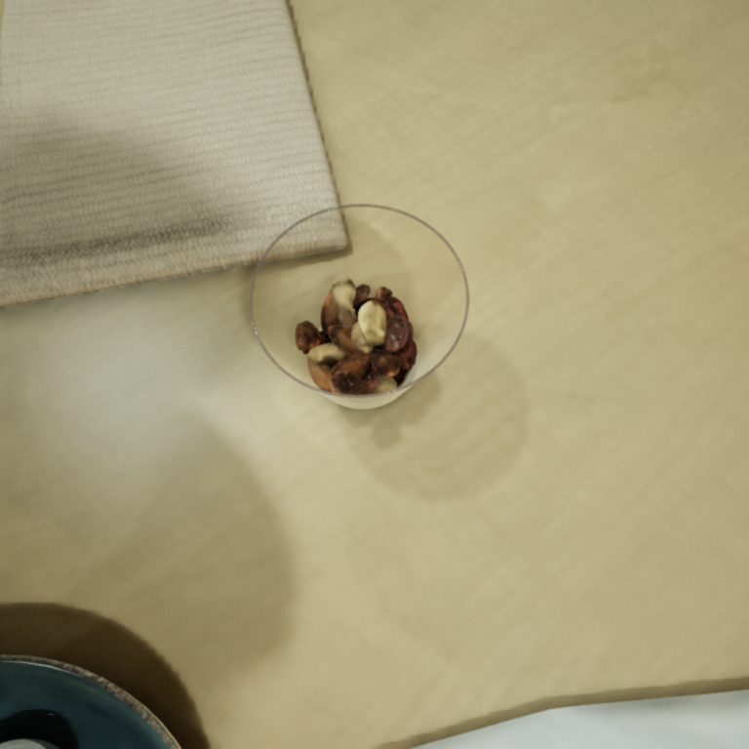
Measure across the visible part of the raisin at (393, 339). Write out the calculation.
Actual span ≈ 1.7 cm
Opposite edges: (390, 352), (399, 317)
Apparent span = √((399 − 390)² + (352 − 317)²) = 36 px
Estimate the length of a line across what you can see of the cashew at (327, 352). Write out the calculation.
Actual span ≈ 1.6 cm
Opposite edges: (307, 354), (343, 351)
Apparent span = √((343 − 307)² + (354 − 351)²) = 36 px
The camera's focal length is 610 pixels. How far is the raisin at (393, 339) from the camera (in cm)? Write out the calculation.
Depth = focal length × actual span / apparent span = 610 × 1.7 / 36 = 28.8 cm
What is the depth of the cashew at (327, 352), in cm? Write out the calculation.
Depth = focal length × actual span / apparent span = 610 × 1.6 / 36 = 27.1 cm
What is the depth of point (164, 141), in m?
0.348
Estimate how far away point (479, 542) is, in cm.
27.8
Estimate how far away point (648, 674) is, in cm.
25.8
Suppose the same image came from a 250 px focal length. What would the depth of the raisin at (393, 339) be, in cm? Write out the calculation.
Depth = focal length × actual span / apparent span = 250 × 1.7 / 36 = 11.8 cm
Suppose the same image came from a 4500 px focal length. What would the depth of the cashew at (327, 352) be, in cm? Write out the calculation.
Depth = focal length × actual span / apparent span = 4500 × 1.6 / 36 = 200.0 cm
